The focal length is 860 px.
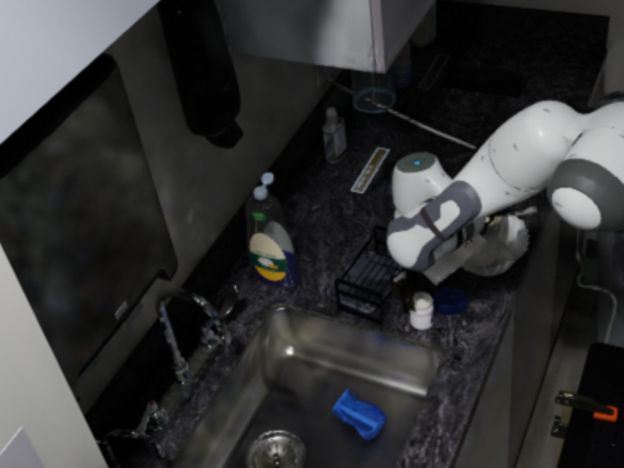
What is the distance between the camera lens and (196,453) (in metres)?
1.683

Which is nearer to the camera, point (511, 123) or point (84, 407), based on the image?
point (511, 123)

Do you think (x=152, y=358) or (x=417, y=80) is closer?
(x=152, y=358)

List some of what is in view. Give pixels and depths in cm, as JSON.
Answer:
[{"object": "small clear bottle", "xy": [337, 134], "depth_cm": 214.0}, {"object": "sink strainer", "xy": [275, 456], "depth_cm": 175.6}, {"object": "blue sponge", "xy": [355, 407], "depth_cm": 178.6}, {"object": "clear dish soap bottle", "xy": [271, 239], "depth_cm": 178.4}, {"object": "black wire rack", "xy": [369, 269], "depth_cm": 189.9}]

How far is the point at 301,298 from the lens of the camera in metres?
1.863

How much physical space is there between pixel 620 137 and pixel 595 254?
6.417 ft

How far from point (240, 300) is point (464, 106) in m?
0.859

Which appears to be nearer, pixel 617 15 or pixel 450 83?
pixel 617 15

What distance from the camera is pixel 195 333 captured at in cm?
182.4

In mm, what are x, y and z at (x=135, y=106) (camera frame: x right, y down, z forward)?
(-316, -228, 1516)

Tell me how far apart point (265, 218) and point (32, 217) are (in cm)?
77.3

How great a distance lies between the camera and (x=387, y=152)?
220.1 centimetres

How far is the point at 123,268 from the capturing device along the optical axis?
1.208 metres

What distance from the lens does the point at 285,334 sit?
1.920 meters

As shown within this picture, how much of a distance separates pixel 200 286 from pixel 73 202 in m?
0.781

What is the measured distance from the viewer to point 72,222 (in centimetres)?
108.1

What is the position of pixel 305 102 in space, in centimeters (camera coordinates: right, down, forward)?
(-1.6, -33.4, 216.9)

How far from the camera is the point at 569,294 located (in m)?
2.851
